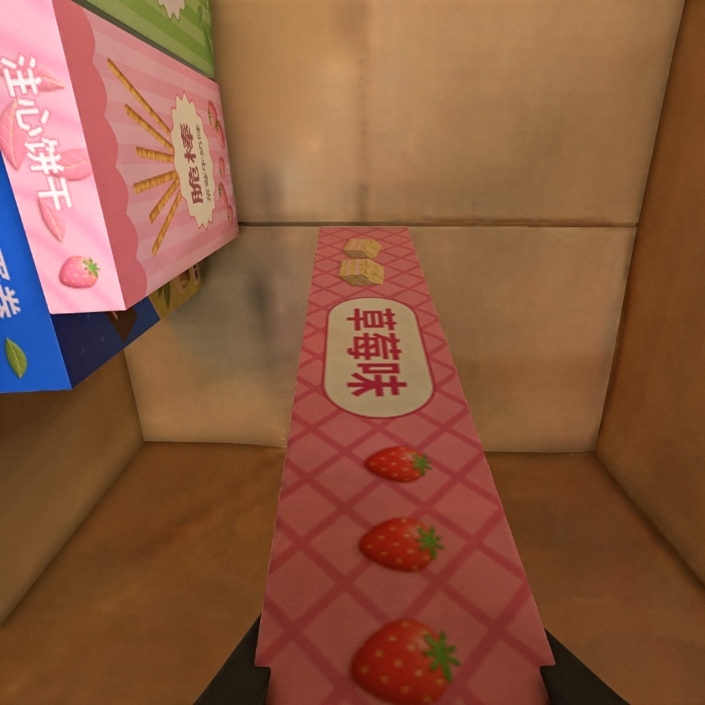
The horizontal and vertical correction to target the pink biscuit box at pixel <76, 96> is 3.1 inches left and 3.9 inches up.
Measured along the approach axis, the fingertips are short of the pink biscuit box at pixel <76, 96> by 2.7 inches.
